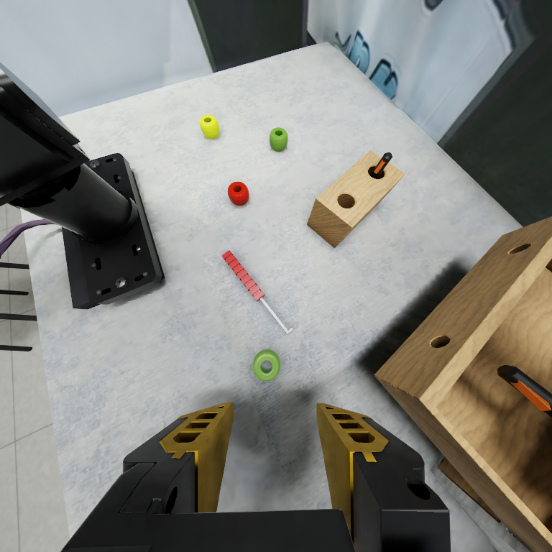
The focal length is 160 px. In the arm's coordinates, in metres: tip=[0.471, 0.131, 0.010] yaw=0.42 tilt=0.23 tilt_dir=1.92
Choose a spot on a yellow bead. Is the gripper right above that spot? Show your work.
Yellow bead: pixel (210, 129)
Where the gripper would land: (274, 385)
Offset right in the image ~ -0.097 m
Offset up in the image ~ 0.348 m
Image right, in the arm's axes = (cos(yaw), sin(yaw)) = (cos(0.42), sin(0.42)) = (0.913, 0.408)
Image up, in the arm's axes = (-sin(yaw), cos(yaw)) = (-0.408, 0.913)
Move = offset right * image right + offset up * image up = -0.097 * (0.913, 0.408) + 0.348 * (-0.408, 0.913) = (-0.231, 0.278) m
Target = tip + move = (0.471, 0.131) + (-0.231, 0.278) = (0.240, 0.409) m
Distance to move = sqrt((-0.231)**2 + 0.278**2) = 0.361 m
Lined up (within 0.02 m)? 0.361 >= 0.02, so no
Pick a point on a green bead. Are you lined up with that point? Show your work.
Green bead: pixel (260, 356)
Where the gripper would land: (274, 385)
Offset right in the image ~ -0.013 m
Offset up in the image ~ 0.031 m
Image right, in the arm's axes = (cos(yaw), sin(yaw)) = (cos(0.42), sin(0.42)) = (0.913, 0.408)
Image up, in the arm's axes = (-sin(yaw), cos(yaw)) = (-0.408, 0.913)
Move = offset right * image right + offset up * image up = -0.013 * (0.913, 0.408) + 0.031 * (-0.408, 0.913) = (-0.025, 0.023) m
Target = tip + move = (0.471, 0.131) + (-0.025, 0.023) = (0.446, 0.154) m
Distance to move = sqrt((-0.025)**2 + 0.023**2) = 0.034 m
Lined up (within 0.02 m)? 0.034 >= 0.02, so no
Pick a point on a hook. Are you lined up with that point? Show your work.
Hook: pixel (236, 265)
Where the gripper would land: (274, 385)
Offset right in the image ~ -0.045 m
Offset up in the image ~ 0.129 m
Image right, in the arm's axes = (cos(yaw), sin(yaw)) = (cos(0.42), sin(0.42)) = (0.913, 0.408)
Image up, in the arm's axes = (-sin(yaw), cos(yaw)) = (-0.408, 0.913)
Move = offset right * image right + offset up * image up = -0.045 * (0.913, 0.408) + 0.129 * (-0.408, 0.913) = (-0.094, 0.099) m
Target = tip + move = (0.471, 0.131) + (-0.094, 0.099) = (0.377, 0.230) m
Distance to move = sqrt((-0.094)**2 + 0.099**2) = 0.137 m
Lined up (within 0.02 m)? 0.137 >= 0.02, so no
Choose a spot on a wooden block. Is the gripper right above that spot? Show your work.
Wooden block: pixel (338, 223)
Where the gripper would land: (274, 385)
Offset right in the image ~ 0.070 m
Offset up in the image ~ 0.168 m
Image right, in the arm's axes = (cos(yaw), sin(yaw)) = (cos(0.42), sin(0.42)) = (0.913, 0.408)
Image up, in the arm's axes = (-sin(yaw), cos(yaw)) = (-0.408, 0.913)
Move = offset right * image right + offset up * image up = 0.070 * (0.913, 0.408) + 0.168 * (-0.408, 0.913) = (-0.005, 0.182) m
Target = tip + move = (0.471, 0.131) + (-0.005, 0.182) = (0.466, 0.313) m
Distance to move = sqrt((-0.005)**2 + 0.182**2) = 0.182 m
Lined up (within 0.02 m)? 0.182 >= 0.02, so no
